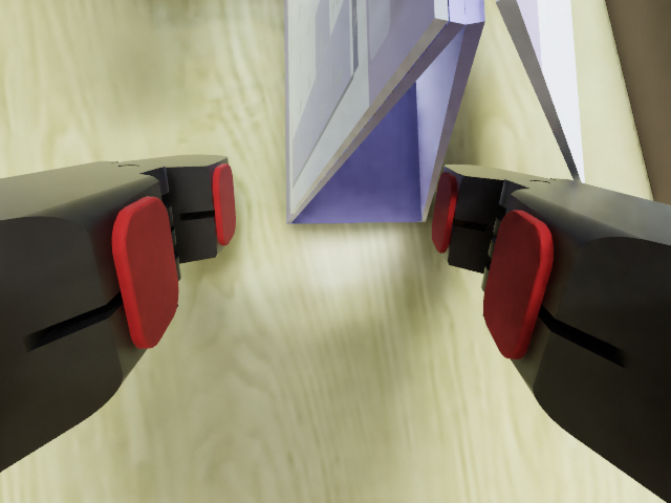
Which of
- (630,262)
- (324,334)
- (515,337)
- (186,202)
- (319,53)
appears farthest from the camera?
(324,334)

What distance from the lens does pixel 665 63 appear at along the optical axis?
0.19 m

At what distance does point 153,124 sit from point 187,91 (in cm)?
2.9

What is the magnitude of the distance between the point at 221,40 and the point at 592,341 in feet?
0.80

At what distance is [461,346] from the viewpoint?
0.20 m

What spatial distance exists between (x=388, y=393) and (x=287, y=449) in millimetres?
67

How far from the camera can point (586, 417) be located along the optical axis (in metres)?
0.06

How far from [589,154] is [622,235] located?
0.666ft

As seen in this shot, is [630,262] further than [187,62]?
No

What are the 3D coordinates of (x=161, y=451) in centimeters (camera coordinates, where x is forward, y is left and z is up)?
(19.0, 10.0, -11.5)

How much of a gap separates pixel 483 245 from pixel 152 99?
21.1 cm

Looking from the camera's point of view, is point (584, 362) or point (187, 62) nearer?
point (584, 362)

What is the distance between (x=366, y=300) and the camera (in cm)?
20.0

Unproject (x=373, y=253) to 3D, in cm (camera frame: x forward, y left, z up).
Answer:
(20.2, -2.3, -0.1)

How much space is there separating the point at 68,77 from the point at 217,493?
0.877 ft

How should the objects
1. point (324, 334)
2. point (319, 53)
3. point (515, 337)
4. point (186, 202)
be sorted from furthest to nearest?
point (324, 334), point (186, 202), point (319, 53), point (515, 337)

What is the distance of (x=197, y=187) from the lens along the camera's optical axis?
126mm

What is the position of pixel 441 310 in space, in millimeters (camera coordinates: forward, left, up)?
(200, -65, -36)

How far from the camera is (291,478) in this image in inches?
7.52

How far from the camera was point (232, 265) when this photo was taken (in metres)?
0.20

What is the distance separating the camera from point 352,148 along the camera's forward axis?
0.273ft

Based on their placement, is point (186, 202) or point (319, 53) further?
point (186, 202)

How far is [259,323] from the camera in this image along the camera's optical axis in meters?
0.20
